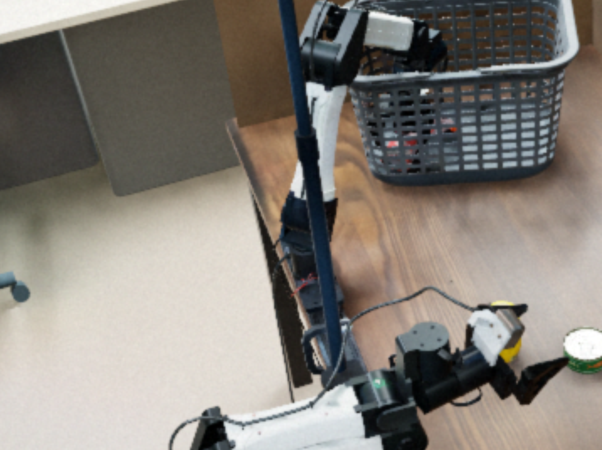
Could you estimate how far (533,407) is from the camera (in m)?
1.853

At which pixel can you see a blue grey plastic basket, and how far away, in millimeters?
(518, 133), 2203 millimeters

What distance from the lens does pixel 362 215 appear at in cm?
228.6

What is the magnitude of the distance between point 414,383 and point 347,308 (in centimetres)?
49.6

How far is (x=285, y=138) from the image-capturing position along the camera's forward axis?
2521mm

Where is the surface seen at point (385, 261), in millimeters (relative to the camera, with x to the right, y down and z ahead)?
(154, 65, 2174)

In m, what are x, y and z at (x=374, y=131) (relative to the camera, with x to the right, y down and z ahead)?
(0.139, -0.176, 2.297)

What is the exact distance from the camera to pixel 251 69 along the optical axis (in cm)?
250.3

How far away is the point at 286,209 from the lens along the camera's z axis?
2.054 metres

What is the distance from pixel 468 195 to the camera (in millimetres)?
2288

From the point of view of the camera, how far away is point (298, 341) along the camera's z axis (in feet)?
9.478

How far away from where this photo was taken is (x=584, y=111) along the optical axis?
8.030 feet
